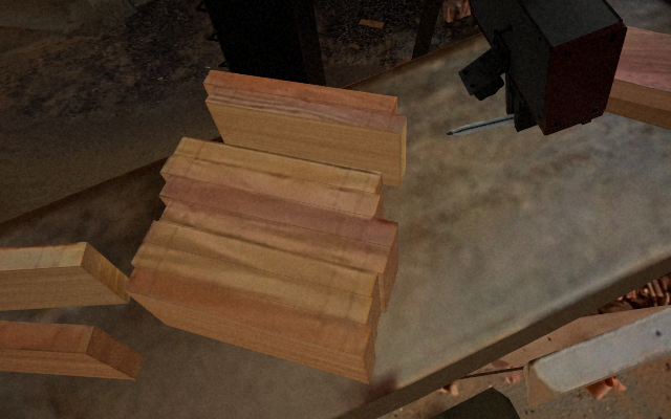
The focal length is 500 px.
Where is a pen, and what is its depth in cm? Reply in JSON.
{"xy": [492, 122], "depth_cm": 45.8}
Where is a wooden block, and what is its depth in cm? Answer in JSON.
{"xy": [349, 257], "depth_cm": 35.9}
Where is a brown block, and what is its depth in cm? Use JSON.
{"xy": [618, 108], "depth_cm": 49.1}
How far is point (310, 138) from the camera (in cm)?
45.6
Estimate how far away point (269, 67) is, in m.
1.004
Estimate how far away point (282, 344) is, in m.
0.359
